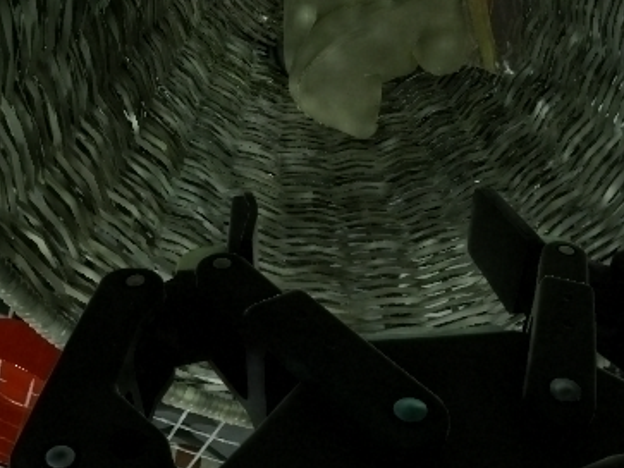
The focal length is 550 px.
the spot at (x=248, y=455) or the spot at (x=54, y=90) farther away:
The spot at (x=54, y=90).
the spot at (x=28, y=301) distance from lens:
15.5cm.
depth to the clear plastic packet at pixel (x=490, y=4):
26.7cm.
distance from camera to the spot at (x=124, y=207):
21.9cm.
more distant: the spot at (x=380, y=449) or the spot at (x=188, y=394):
The spot at (x=188, y=394).
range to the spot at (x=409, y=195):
29.7cm.
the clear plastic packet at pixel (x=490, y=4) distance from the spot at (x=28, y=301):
26.1cm.
